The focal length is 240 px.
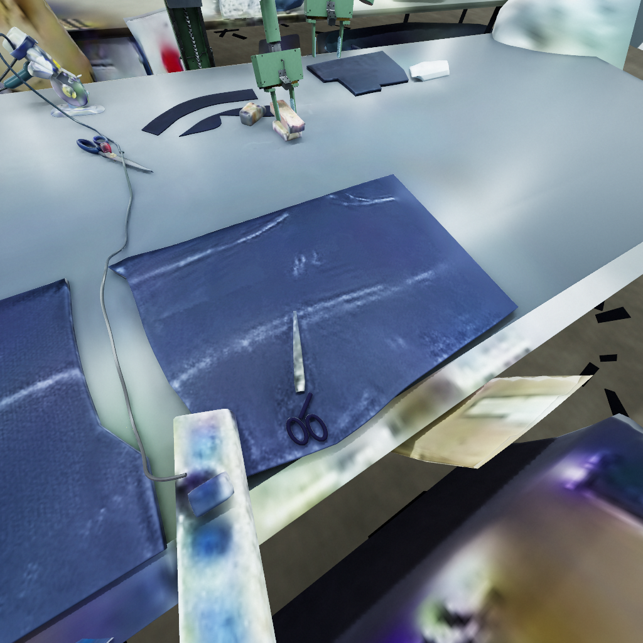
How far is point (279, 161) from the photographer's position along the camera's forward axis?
856mm

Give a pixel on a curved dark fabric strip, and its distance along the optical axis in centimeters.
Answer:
[176, 115], 91.3 centimeters

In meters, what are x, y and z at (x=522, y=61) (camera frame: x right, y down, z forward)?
(1.188, -1.536, 1.445)

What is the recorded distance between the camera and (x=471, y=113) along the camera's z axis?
1.121 metres

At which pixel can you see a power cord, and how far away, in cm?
[110,335], 51.5 cm

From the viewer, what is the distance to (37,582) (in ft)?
1.206

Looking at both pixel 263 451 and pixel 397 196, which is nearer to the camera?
pixel 263 451

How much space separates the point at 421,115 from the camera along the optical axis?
107.6cm

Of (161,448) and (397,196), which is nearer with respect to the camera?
(161,448)

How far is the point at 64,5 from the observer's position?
141.2 cm

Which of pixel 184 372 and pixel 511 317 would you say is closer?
pixel 184 372

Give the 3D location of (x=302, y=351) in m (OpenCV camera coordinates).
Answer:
(-0.041, 0.067, 0.548)

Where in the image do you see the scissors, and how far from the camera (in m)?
(296,338), 0.553 m

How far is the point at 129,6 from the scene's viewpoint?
1.482 m

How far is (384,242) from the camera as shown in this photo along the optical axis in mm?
710

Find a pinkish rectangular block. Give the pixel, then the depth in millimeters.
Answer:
[289, 117], 859 millimeters

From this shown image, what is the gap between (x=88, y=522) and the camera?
1.315 feet

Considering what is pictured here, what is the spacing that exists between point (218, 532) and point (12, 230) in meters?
0.901

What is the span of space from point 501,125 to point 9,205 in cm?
180.6

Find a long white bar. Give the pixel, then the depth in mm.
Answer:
(208, 525), 353 mm

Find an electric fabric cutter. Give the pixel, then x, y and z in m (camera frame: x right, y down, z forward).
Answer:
(78, 96), at (-0.840, -0.777, 0.846)

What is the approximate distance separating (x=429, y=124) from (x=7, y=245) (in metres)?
1.478

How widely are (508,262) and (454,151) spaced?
1.809 feet
